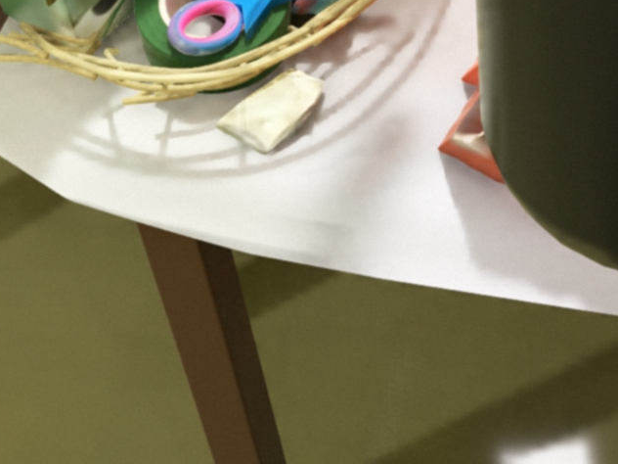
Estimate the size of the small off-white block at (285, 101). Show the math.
Real span ≈ 5.1 cm
Opposite edges: (239, 140), (314, 78)
Apparent span = √((314 − 239)² + (140 − 78)²) = 97 px
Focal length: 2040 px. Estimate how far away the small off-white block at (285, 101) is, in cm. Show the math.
Depth = focal length × real span / apparent span = 2040 × 5.1 / 97 = 107.3 cm
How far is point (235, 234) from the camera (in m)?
1.021
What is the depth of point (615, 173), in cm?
43.7
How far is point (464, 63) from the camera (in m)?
1.053
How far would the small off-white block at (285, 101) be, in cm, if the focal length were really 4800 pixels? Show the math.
Depth = focal length × real span / apparent span = 4800 × 5.1 / 97 = 252.4 cm
